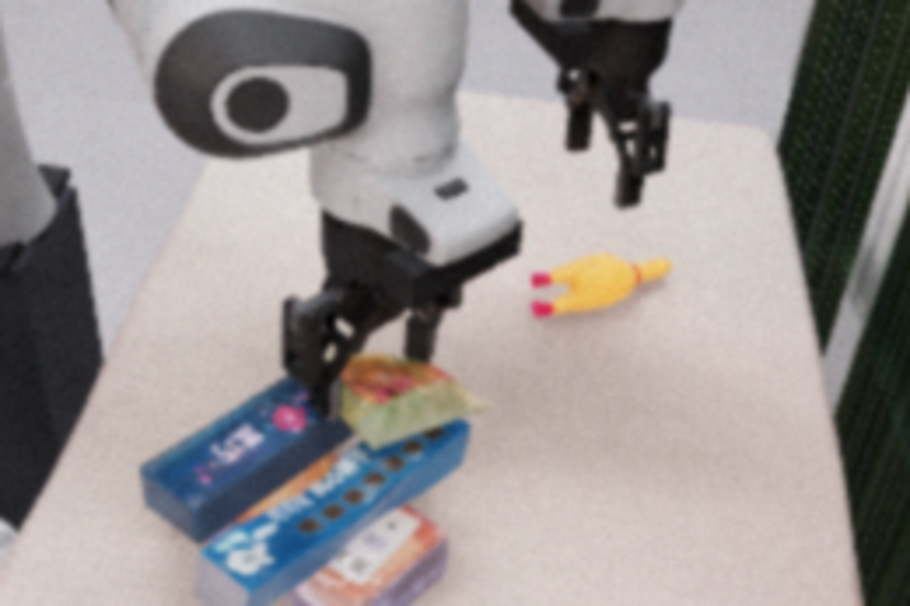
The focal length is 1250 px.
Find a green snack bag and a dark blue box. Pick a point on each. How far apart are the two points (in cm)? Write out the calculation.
Green snack bag: at (421, 404), depth ≈ 84.8 cm
Dark blue box: at (197, 506), depth ≈ 81.2 cm
Offset across the image ≈ 15.5 cm
Depth offset = 84.8 − 81.2 = 3.6 cm
Distance = √(offset across the image² + depth offset²) = √(15.5² + 3.6²) = 15.9 cm
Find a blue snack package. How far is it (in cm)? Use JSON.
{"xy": [288, 558], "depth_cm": 78.5}
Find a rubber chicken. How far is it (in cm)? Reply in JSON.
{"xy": [589, 281], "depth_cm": 112.0}
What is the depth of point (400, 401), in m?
0.843
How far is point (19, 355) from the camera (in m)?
1.170
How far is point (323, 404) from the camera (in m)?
0.827
